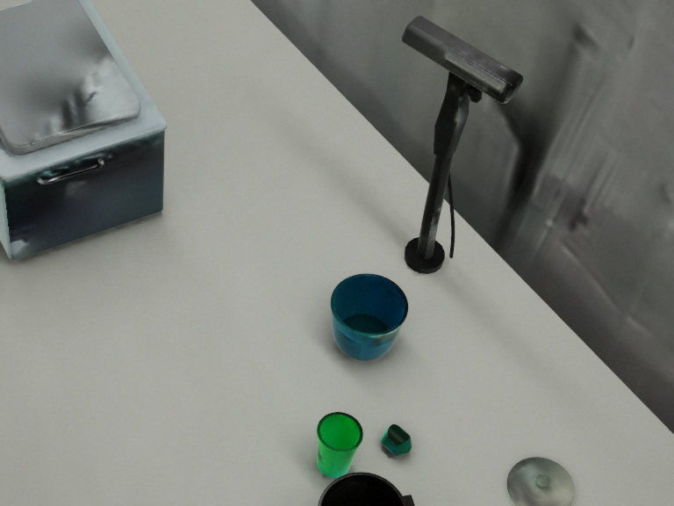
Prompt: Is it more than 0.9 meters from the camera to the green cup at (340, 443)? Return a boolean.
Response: True

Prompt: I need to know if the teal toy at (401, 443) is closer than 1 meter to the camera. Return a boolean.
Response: False

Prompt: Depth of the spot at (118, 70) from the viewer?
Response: Its depth is about 2.15 meters.

